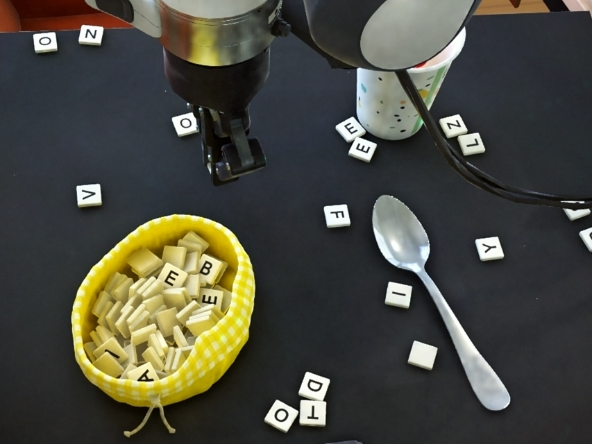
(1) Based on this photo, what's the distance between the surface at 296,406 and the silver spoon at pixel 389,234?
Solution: About 168 mm apart.
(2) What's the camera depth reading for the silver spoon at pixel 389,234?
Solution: About 972 mm from the camera.
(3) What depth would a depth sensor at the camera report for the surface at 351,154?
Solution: Estimated at 1016 mm.
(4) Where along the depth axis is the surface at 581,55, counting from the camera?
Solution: Roughly 1099 mm.
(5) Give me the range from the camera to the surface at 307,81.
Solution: Roughly 1060 mm.
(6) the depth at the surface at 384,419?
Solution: The depth is 893 mm.
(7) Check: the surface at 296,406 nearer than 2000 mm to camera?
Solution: Yes
